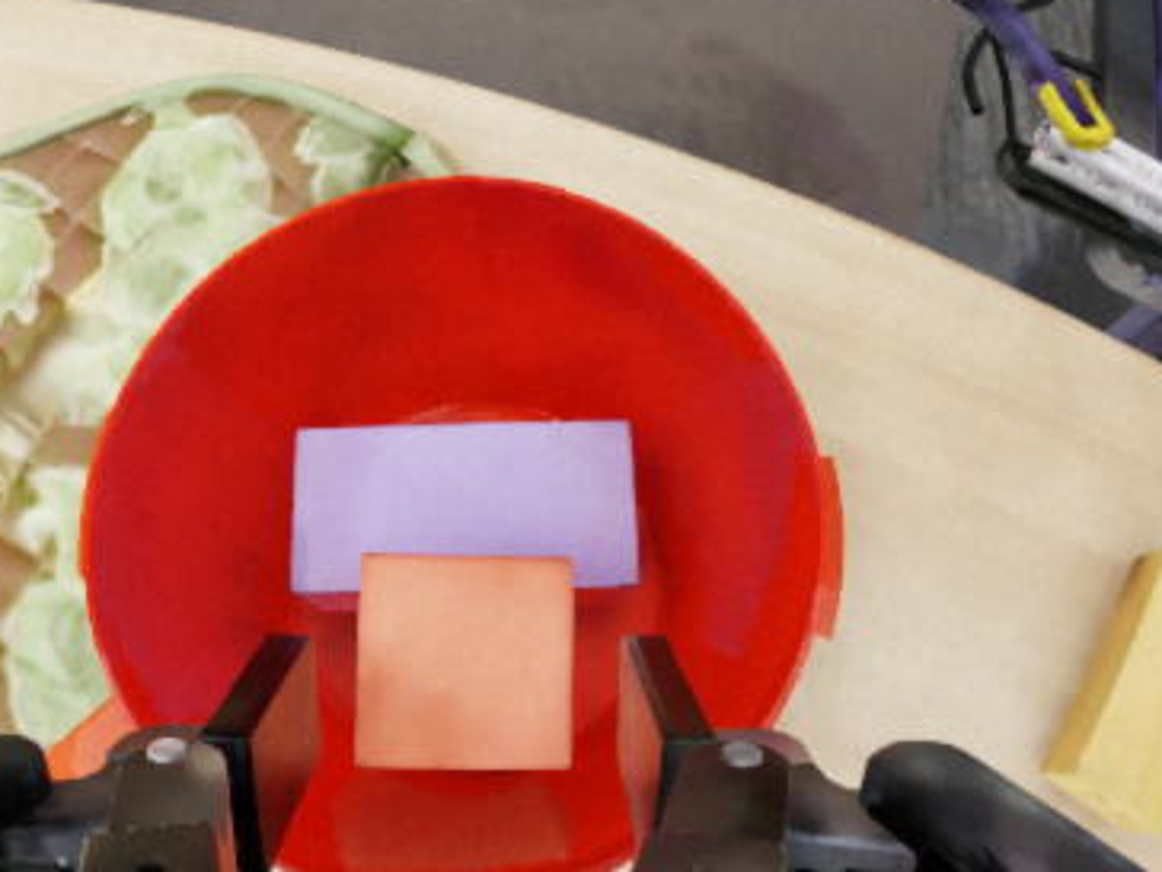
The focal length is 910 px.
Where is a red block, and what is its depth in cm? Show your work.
Position in the image: (486, 672)
Edges: (357, 659), (570, 664)
Size in the image = √((570 − 357)² + (664 − 659)²) = 213 px
Actual size ≈ 3.5 cm
Depth = focal length × actual size ÷ size in the image = 910 × 3.5 ÷ 213 = 15.0 cm
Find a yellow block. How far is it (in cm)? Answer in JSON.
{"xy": [1131, 688], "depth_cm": 20.1}
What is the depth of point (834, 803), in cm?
9.0
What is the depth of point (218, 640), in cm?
20.1
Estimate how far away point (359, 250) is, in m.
0.192
